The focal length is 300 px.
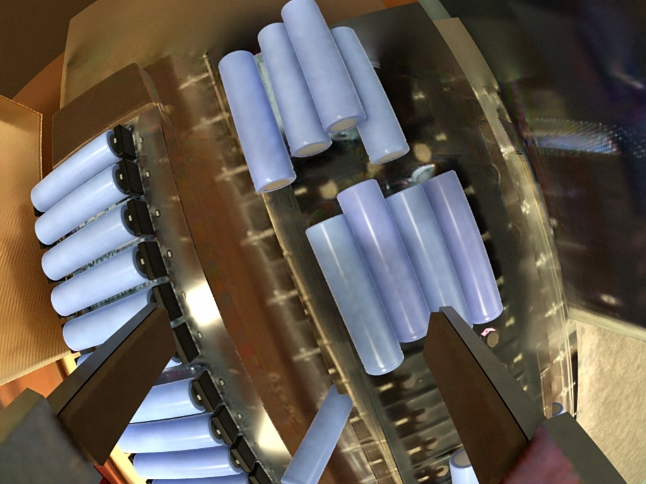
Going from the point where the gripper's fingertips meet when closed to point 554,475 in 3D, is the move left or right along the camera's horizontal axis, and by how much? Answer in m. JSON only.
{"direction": "right", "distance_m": 0.040}

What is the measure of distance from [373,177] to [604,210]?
12.9cm

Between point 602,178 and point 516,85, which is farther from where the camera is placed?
point 516,85

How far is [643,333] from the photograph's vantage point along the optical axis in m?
0.086

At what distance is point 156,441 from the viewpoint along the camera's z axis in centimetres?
10.8

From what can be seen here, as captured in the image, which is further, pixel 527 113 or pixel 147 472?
pixel 527 113

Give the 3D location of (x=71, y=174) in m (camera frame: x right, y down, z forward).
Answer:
(-0.128, -0.034, 0.109)

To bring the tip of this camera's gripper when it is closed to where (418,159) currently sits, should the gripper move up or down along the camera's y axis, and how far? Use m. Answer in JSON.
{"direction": "up", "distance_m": 0.066}

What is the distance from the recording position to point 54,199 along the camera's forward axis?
0.114 meters

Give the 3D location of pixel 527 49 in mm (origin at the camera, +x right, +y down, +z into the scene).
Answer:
(116, -109, 114)

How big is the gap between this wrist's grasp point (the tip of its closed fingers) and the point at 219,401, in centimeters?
8.1

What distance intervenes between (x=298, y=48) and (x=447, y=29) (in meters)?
0.122

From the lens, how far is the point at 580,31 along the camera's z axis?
7.4 centimetres

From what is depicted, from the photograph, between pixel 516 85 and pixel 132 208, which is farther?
pixel 516 85

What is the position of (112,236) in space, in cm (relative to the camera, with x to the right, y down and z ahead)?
(-9.5, -0.2, 11.0)

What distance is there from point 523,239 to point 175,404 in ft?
0.630

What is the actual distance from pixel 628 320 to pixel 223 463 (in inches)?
8.95

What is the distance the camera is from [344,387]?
0.504 ft

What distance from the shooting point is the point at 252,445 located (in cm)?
12.7

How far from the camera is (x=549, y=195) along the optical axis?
0.486ft

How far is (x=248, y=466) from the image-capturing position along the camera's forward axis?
0.115m

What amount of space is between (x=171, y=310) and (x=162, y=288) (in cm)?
1.1

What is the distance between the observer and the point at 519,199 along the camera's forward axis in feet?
0.506

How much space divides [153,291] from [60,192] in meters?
0.082

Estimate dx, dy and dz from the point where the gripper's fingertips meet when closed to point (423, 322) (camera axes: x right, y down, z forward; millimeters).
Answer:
(50, 8, 39)
